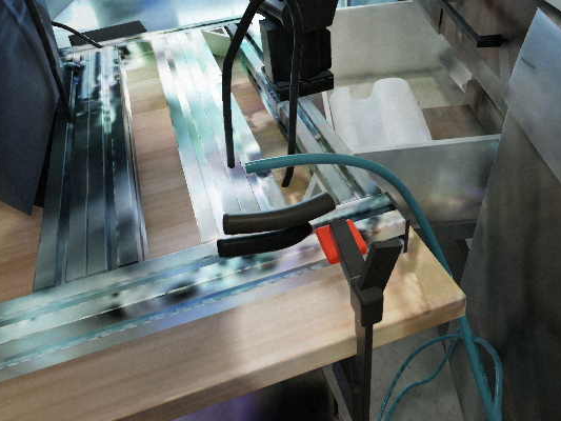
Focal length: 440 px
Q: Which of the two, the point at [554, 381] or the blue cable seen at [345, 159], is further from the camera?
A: The point at [554, 381] is the more distant one.
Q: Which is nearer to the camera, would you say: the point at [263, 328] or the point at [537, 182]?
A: Pretty sure it's the point at [263, 328].
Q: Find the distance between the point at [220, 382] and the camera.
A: I'd say 11.2 inches.
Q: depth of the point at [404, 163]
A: 27.0 inches, roughly.
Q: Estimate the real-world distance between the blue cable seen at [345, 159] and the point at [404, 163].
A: 15.2 inches or so.
